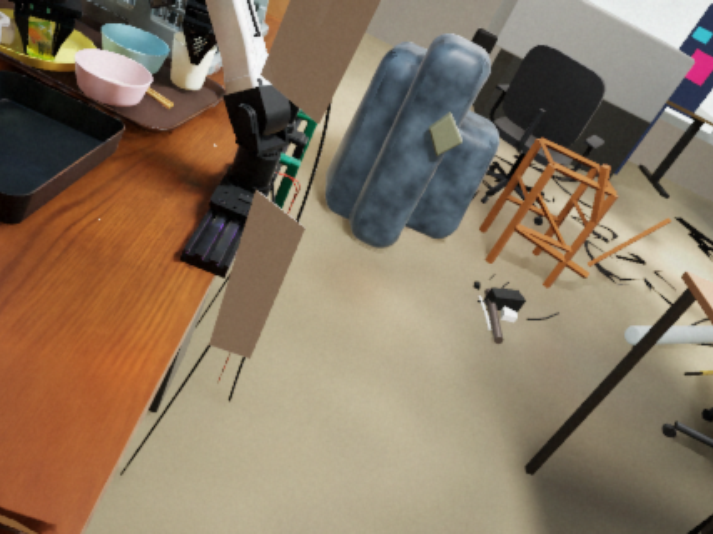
depth from camera for the black bin at (x=22, y=159)
806 mm.
Q: distance between the light pink bowl at (x=96, y=82) and the black bin at (x=22, y=159)?
221 mm.
Can you tell how much farther the camera is from point (x=189, y=92) than from point (x=111, y=214)?
373 mm.
What's the depth of the light pink bowl at (x=96, y=82) in this frame?
968 mm.
